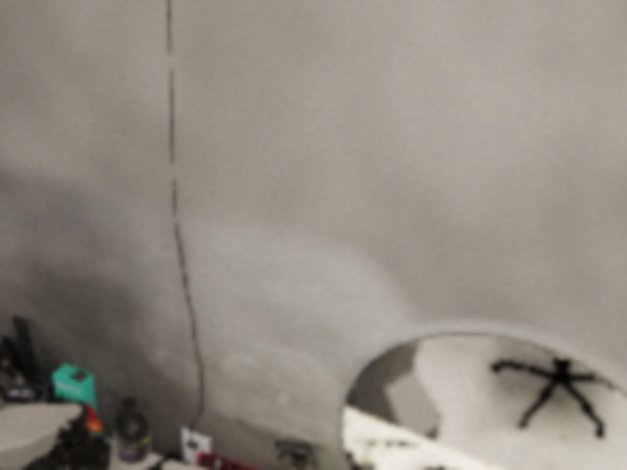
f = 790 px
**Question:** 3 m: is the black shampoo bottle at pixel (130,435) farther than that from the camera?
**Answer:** no

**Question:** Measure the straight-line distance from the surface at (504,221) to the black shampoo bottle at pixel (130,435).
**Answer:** around 1.10 m

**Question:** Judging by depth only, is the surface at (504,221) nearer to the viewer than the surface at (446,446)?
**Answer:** yes

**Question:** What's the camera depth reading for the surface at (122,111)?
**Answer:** around 1.51 m

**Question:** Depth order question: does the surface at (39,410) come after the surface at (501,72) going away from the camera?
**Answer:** yes

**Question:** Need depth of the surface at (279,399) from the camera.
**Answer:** around 1.74 m

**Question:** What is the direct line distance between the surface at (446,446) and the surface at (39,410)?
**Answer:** around 0.81 m

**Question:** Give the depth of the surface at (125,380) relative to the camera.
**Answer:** around 1.93 m

